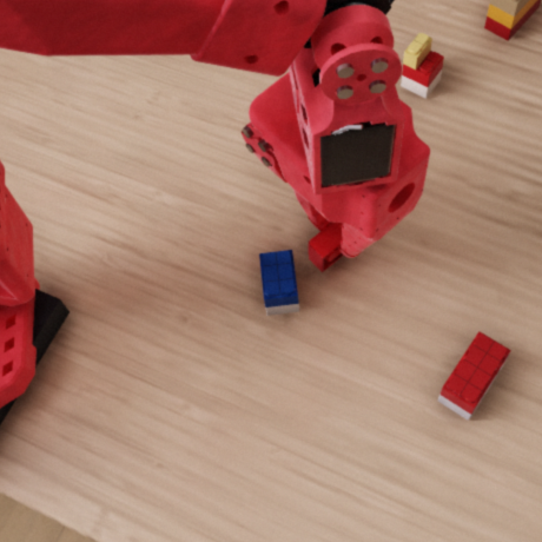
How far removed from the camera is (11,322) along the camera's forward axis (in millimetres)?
387

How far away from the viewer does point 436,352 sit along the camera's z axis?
38.7cm

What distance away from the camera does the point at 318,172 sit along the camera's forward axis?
11.17 inches

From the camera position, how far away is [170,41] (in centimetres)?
22.7

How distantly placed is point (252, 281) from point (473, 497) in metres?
0.141

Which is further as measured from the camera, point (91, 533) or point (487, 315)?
point (487, 315)

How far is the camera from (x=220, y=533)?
36.0cm

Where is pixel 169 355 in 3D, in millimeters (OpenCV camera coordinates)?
(-48, 39, 396)

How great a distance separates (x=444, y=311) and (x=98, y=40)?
0.233 m

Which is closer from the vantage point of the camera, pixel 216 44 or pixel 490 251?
pixel 216 44

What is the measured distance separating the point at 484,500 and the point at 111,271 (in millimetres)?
204

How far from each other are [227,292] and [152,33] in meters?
0.200

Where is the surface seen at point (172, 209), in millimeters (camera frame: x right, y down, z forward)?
(-50, -32, 430)

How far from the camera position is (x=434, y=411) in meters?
0.375

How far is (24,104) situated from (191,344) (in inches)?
6.96

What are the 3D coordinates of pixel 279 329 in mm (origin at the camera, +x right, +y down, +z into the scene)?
(4, 27, 398)

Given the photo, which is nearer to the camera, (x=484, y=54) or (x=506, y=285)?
(x=506, y=285)

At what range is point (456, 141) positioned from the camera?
43.5 cm

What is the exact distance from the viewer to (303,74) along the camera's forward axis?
0.897ft

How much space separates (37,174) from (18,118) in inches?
1.60

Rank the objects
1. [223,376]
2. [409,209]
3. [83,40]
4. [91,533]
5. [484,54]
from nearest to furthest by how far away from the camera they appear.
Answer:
[83,40] < [409,209] < [91,533] < [223,376] < [484,54]

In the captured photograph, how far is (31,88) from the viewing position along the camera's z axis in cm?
47.1

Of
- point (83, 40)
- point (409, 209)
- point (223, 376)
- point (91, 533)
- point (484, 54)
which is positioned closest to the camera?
point (83, 40)
